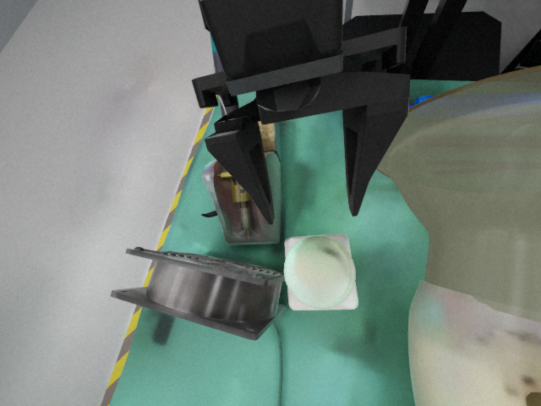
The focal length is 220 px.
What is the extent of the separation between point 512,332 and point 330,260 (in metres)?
0.100

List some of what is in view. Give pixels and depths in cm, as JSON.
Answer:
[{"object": "dark grey fan", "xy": [218, 294], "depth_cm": 15.9}, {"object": "soldering iron", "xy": [244, 216], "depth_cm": 25.1}]

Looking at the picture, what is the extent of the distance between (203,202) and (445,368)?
0.965ft

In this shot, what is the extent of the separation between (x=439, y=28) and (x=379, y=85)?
2.903 ft

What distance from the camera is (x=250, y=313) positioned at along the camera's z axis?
0.167 metres

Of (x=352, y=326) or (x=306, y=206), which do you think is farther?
(x=306, y=206)

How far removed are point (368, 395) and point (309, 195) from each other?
0.713 feet

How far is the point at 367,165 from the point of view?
0.124m

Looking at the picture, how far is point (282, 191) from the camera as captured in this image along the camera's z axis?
0.979 ft

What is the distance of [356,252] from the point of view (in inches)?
10.09

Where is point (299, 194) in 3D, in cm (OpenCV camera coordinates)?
(3.9, -1.1, 29.2)

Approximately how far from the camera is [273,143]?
28.8 centimetres

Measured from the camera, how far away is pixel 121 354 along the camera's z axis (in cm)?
104.3

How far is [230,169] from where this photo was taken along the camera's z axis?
0.131 m

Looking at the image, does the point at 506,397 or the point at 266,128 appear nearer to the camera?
the point at 506,397

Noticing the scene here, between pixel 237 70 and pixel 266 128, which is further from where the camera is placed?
pixel 266 128

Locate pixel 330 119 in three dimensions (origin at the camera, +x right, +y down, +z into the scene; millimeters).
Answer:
(86, -120, 314)

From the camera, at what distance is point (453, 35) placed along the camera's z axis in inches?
34.12
